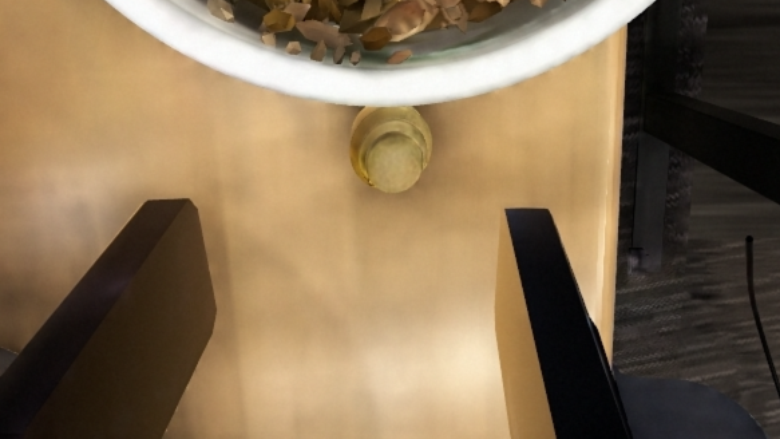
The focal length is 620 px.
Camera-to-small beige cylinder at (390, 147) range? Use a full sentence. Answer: The estimated depth of the small beige cylinder at (390, 147) from the camera is 9cm.
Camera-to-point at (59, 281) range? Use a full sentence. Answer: The estimated depth of the point at (59, 281) from the camera is 13cm.
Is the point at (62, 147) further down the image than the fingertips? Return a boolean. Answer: False.
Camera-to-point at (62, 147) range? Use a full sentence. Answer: The estimated depth of the point at (62, 147) from the camera is 12cm.
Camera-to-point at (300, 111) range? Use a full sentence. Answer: The estimated depth of the point at (300, 111) from the camera is 12cm.
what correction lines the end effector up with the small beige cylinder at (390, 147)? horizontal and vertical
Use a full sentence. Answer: Aiming the tool tip at the small beige cylinder at (390, 147) without moving forward requires 0cm to the right and 1cm up.
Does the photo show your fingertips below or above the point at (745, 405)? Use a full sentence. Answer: The fingertips appear above the point at (745, 405) in the photo.
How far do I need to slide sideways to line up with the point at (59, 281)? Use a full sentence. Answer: Laterally, the point at (59, 281) lies away from the gripper tips by 7cm to the left.
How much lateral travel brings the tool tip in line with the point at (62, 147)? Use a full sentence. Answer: The off-center distance of the point at (62, 147) from the gripper centerline is 6cm to the left.
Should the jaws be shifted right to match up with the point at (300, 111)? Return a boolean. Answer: false
